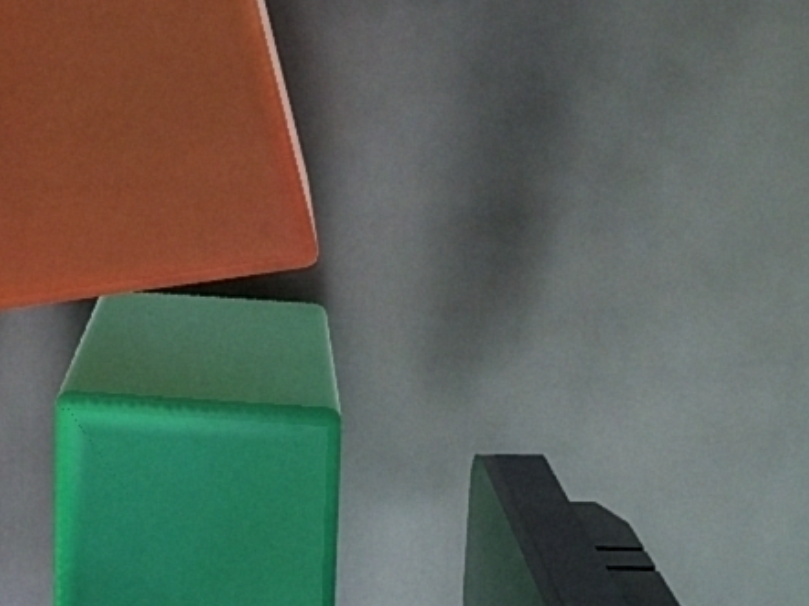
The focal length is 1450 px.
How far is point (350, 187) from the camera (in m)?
0.172
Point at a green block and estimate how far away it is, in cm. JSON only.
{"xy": [242, 400], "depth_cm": 13.9}
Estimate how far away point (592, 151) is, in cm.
16.9
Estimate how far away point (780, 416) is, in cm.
17.6
